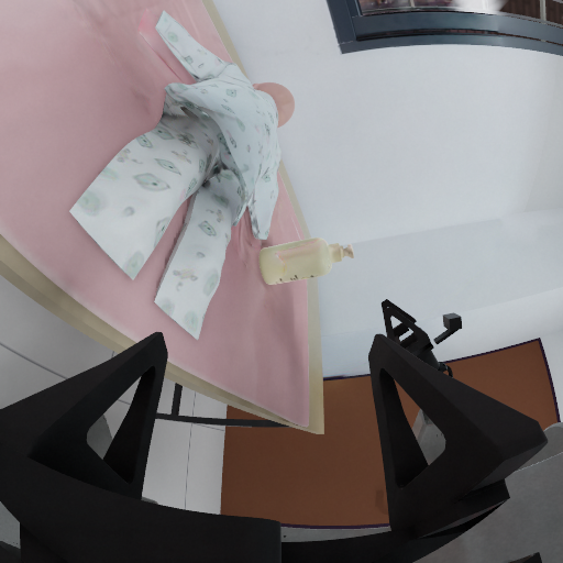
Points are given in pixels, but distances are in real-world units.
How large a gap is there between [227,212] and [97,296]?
19.1cm

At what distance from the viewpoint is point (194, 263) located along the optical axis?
263 mm

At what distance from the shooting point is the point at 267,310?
20.50 inches

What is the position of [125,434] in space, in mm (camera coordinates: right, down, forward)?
(-59, 58, 84)

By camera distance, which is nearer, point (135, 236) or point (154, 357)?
point (154, 357)

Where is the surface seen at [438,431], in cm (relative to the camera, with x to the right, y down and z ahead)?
(28.5, 27.3, 40.7)

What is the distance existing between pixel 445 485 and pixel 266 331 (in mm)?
452

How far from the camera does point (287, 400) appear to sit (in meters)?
0.541

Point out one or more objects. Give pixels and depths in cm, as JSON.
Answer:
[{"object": "white patterned baby clothes", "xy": [225, 105], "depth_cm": 33.6}, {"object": "pump bottle", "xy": [309, 261], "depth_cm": 48.8}]

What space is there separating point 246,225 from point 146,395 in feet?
1.367

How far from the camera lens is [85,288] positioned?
0.534 feet

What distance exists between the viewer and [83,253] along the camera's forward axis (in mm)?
164

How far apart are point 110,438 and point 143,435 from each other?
0.754m

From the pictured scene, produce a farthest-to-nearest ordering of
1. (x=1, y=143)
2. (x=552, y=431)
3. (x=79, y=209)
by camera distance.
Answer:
(x=552, y=431) > (x=79, y=209) > (x=1, y=143)

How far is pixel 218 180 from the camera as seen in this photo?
1.108ft

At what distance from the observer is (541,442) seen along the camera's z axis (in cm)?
3.6

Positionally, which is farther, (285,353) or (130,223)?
(285,353)

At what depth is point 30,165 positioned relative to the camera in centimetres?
11.9
